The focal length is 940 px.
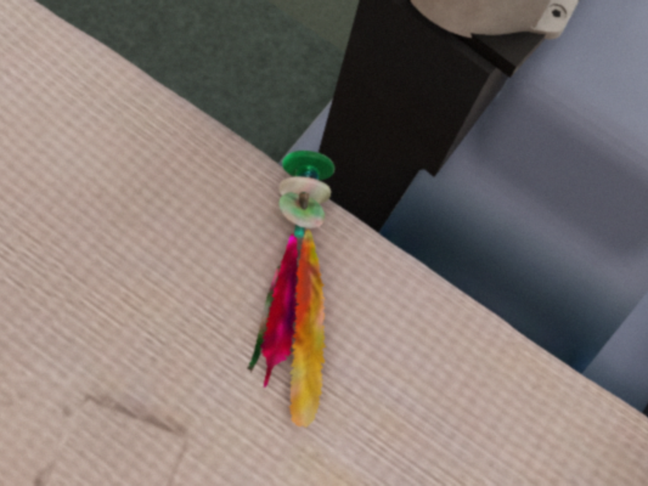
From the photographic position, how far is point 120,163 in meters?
0.73

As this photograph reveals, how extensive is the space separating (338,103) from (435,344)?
15.33 inches

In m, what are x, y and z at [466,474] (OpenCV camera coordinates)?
(0.102, 0.166, 0.671)

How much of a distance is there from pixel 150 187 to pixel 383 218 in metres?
0.46

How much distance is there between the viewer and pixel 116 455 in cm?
64.4

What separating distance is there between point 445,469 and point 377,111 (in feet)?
1.40

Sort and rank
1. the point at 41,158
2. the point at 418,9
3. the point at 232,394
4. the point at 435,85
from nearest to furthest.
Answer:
the point at 232,394 → the point at 41,158 → the point at 418,9 → the point at 435,85

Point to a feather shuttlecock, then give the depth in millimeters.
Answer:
(311, 165), 717 millimeters

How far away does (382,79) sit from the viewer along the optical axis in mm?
925

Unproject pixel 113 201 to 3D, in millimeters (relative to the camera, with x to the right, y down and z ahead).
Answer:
(-161, -32, 716)

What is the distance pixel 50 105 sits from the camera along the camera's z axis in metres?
0.74

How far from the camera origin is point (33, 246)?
0.69 meters

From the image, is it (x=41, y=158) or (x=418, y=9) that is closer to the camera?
(x=41, y=158)

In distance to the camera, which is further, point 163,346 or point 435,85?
point 435,85

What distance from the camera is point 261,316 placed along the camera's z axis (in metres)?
0.69

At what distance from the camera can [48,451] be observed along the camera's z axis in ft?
2.10

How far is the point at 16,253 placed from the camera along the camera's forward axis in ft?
2.26

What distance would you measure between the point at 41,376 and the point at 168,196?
0.17 metres
